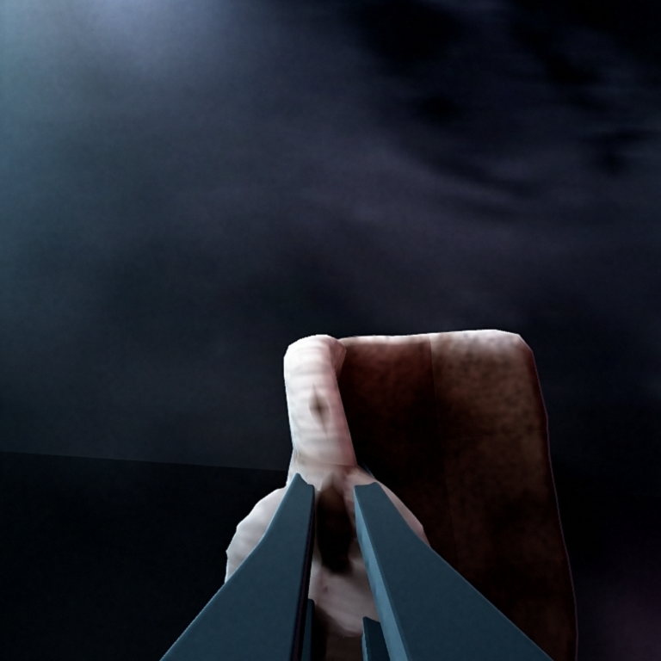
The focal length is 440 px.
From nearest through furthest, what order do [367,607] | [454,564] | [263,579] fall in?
1. [263,579]
2. [367,607]
3. [454,564]

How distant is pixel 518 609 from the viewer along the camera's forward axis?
10.2cm

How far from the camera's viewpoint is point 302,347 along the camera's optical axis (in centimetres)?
10.2

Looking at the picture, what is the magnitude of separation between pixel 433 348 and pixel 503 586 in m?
0.060

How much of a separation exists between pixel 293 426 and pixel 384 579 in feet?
0.136

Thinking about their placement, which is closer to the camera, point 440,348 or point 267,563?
point 267,563

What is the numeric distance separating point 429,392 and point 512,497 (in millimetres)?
33

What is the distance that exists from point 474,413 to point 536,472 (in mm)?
21

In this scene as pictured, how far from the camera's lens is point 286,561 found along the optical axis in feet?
0.215

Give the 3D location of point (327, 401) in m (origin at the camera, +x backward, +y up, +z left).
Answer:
(-0.094, -0.015, 0.001)

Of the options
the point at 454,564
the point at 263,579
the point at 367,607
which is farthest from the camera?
the point at 454,564

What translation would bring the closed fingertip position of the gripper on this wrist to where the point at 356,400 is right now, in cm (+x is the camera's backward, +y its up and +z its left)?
(-1.2, 1.7, -0.7)

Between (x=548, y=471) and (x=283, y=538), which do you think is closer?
(x=283, y=538)

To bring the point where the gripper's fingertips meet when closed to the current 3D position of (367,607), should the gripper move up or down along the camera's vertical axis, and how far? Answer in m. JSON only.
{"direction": "down", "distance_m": 0.018}

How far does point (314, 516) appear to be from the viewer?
0.088 metres

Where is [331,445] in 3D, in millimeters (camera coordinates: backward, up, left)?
(-92, -24, 0)

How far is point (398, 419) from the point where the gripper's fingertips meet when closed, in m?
0.026

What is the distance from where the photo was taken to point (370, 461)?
4.69 inches

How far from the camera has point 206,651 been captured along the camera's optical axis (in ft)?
0.163

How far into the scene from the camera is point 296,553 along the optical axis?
0.067 metres

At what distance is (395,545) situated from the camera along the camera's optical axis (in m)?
0.069

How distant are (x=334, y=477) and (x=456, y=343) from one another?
0.175 feet

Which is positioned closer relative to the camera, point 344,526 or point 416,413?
point 344,526

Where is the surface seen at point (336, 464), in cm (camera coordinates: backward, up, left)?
(-9.1, -2.8, -0.1)

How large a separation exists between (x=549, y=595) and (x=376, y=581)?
0.062 meters

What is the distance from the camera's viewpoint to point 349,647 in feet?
0.298
